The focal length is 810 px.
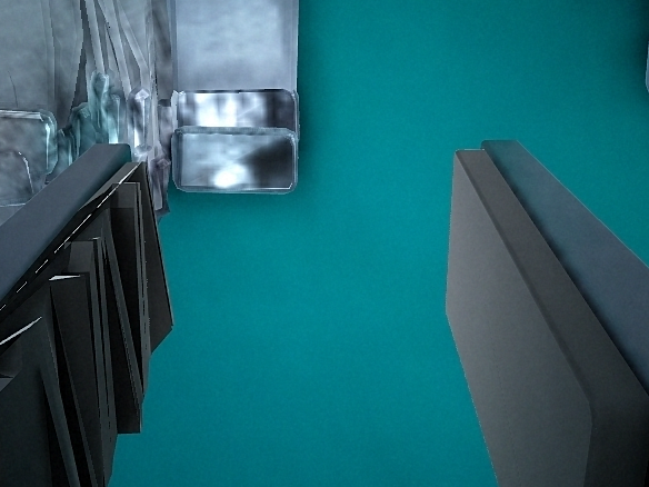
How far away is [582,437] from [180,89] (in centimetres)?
12.1

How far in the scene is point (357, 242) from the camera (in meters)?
0.169

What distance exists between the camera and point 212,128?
152mm

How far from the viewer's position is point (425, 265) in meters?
0.171

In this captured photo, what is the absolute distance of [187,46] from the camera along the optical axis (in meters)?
0.147

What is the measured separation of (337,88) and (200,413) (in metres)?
0.081

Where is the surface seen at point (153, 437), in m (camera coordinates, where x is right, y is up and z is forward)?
(-0.040, -0.045, 0.188)

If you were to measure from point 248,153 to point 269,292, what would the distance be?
3.5 centimetres

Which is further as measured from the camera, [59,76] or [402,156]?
[402,156]

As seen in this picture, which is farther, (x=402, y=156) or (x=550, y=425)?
(x=402, y=156)

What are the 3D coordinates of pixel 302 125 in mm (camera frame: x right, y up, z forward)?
(-4, 23, 159)

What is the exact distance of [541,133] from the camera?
0.526 feet

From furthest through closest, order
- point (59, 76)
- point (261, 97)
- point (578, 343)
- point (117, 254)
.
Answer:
1. point (261, 97)
2. point (59, 76)
3. point (117, 254)
4. point (578, 343)

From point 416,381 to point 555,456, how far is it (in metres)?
0.137

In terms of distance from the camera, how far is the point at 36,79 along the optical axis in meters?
0.127

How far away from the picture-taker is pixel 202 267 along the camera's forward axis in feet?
0.562

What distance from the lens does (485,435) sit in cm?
6.8

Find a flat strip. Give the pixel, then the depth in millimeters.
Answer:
[186,110], 151 millimeters
